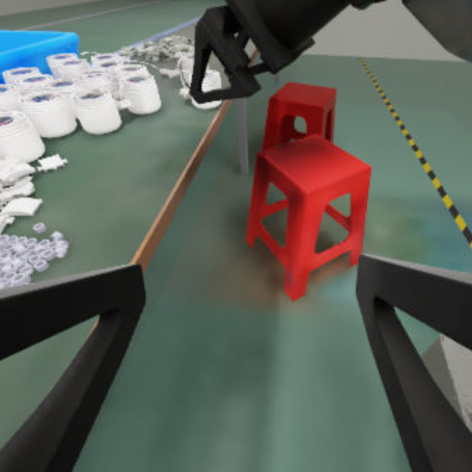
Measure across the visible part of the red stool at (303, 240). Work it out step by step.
True size ≈ 63.1 cm
Edges: (297, 299), (316, 134)
Size in pixels = √((316 − 297)² + (299 − 134)²) = 166 px
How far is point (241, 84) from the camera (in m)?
0.227
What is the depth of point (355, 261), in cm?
117.6
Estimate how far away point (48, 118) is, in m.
0.384
